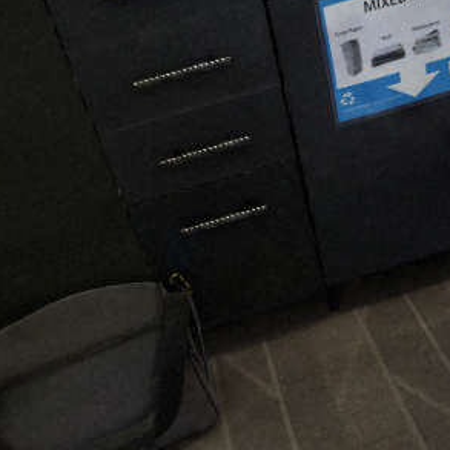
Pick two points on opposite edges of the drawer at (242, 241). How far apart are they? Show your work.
Real size ≈ 30.3 cm
Edges: (150, 268), (310, 222)
Size in the image = √((310 − 150)² + (268 − 222)²) = 166 px
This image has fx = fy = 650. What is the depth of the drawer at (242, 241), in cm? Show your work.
Depth = focal length × real size / size in the image = 650 × 30.3 / 166 = 118.6 cm
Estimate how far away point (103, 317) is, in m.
1.088
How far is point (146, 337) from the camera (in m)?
1.092
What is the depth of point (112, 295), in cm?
110.6
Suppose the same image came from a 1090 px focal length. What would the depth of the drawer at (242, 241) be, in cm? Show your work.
Depth = focal length × real size / size in the image = 1090 × 30.3 / 166 = 199.0 cm
